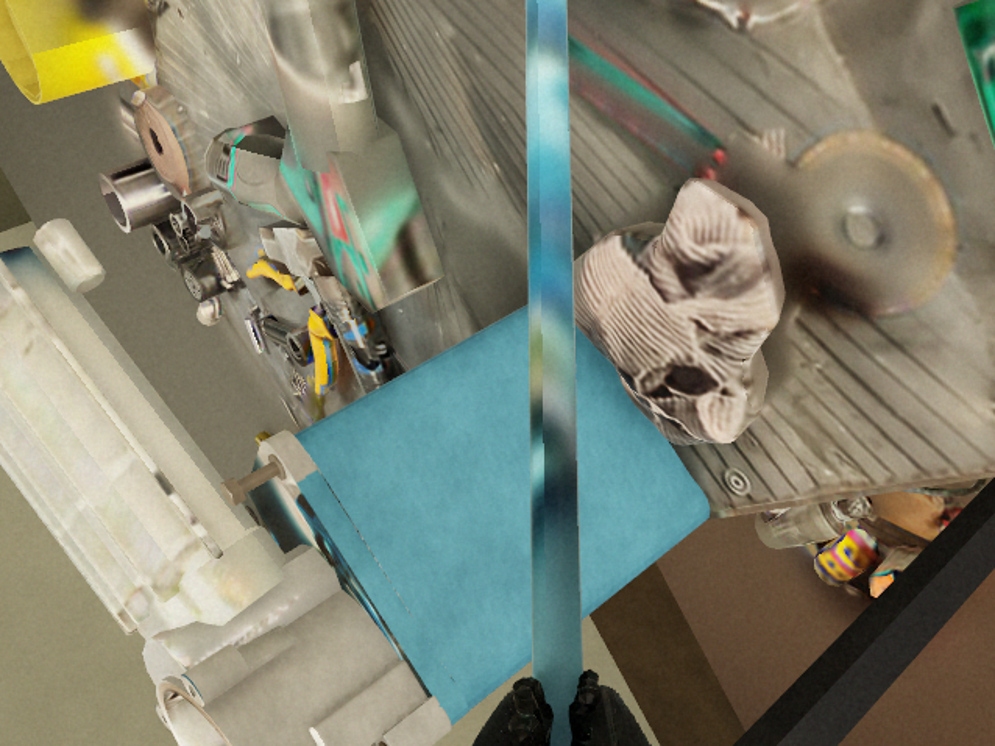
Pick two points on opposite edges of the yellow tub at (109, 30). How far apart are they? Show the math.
True span: about 6.8 cm
Edges: (55, 34), (145, 4)
Span in the image = sqrt((145 - 55)^2 + (34 - 4)^2) = 95 px
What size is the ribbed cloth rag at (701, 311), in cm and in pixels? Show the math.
True span: about 8.4 cm
Edges: (637, 224), (763, 397)
Span in the image = sqrt((763 - 637)^2 + (397 - 224)^2) = 214 px
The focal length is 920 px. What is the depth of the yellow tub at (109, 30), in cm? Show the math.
Distance from the camera = focal length * true span / span in the image = 920 * 6.8 / 95 = 65.9 cm
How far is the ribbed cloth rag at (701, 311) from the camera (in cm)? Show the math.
Distance from the camera = focal length * true span / span in the image = 920 * 8.4 / 214 = 36.1 cm
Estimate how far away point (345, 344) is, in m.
0.641
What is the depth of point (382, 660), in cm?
37.6
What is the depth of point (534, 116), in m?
0.104
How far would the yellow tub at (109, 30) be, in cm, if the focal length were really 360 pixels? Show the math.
Distance from the camera = focal length * true span / span in the image = 360 * 6.8 / 95 = 25.8 cm
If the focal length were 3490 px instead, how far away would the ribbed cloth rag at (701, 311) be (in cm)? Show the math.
Distance from the camera = focal length * true span / span in the image = 3490 * 8.4 / 214 = 137.0 cm
